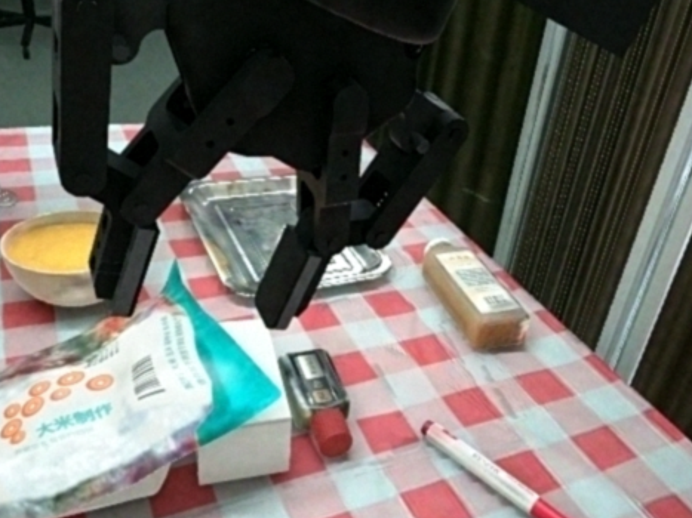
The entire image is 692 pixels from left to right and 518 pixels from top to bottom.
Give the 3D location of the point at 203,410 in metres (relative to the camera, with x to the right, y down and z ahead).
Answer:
(-0.091, 0.098, 0.448)

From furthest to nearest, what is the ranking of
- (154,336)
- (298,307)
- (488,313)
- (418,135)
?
(488,313) → (154,336) → (298,307) → (418,135)

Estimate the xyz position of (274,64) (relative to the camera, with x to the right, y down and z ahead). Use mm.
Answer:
(-20, -55, 198)

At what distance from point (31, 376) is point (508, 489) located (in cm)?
34.7

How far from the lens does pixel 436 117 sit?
24.7cm

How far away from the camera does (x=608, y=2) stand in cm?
15.7

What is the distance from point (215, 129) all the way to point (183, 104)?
0.03 meters

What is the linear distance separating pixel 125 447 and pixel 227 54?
0.32 metres

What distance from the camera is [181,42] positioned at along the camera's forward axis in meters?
0.20

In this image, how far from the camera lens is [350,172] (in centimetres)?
23.2

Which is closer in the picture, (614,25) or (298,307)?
(614,25)

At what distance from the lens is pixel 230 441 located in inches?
18.57

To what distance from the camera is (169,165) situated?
211mm

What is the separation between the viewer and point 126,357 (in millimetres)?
490

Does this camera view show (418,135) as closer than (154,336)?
Yes

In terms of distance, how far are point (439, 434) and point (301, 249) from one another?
0.32 meters

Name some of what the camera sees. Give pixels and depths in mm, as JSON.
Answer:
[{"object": "brown bottle", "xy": [498, 311], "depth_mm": 637}, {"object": "bowl", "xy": [45, 289], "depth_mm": 615}]

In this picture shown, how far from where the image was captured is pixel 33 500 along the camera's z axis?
0.43 meters
